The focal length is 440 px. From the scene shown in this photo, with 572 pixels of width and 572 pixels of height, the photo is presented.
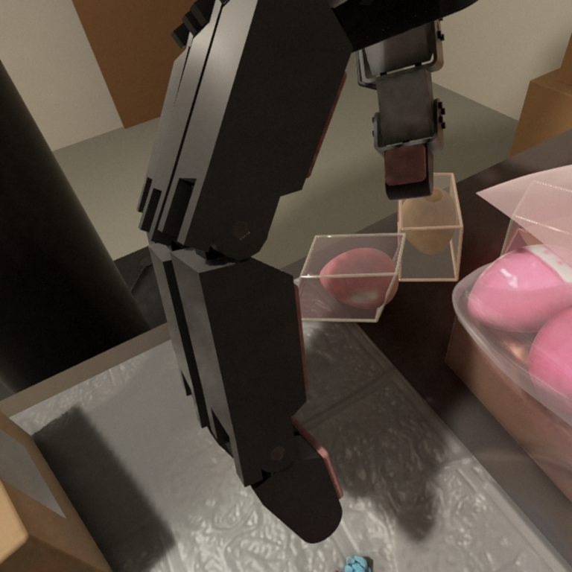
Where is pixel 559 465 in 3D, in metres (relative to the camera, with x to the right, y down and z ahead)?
(0.133, 0.088, 0.216)

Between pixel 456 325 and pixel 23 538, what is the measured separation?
0.222 m

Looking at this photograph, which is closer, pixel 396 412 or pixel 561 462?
pixel 561 462

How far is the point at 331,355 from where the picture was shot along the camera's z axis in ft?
0.980

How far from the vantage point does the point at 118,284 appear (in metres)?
0.487

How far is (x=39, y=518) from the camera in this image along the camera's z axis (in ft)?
0.610

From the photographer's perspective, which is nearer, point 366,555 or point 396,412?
point 366,555

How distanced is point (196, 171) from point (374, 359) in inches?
8.82

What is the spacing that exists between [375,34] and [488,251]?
25.9 cm

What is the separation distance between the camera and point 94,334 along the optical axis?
45.4 centimetres

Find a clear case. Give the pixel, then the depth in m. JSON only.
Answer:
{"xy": [346, 271], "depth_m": 0.288}

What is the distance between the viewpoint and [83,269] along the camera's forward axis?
0.422m

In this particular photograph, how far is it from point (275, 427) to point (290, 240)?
4.609ft

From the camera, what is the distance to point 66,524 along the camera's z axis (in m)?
0.212

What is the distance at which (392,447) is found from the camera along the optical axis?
252 mm

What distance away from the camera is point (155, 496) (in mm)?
249

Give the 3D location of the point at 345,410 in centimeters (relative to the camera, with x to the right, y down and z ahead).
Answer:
(3.7, 7.6, 27.1)

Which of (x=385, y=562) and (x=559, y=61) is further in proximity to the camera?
(x=559, y=61)
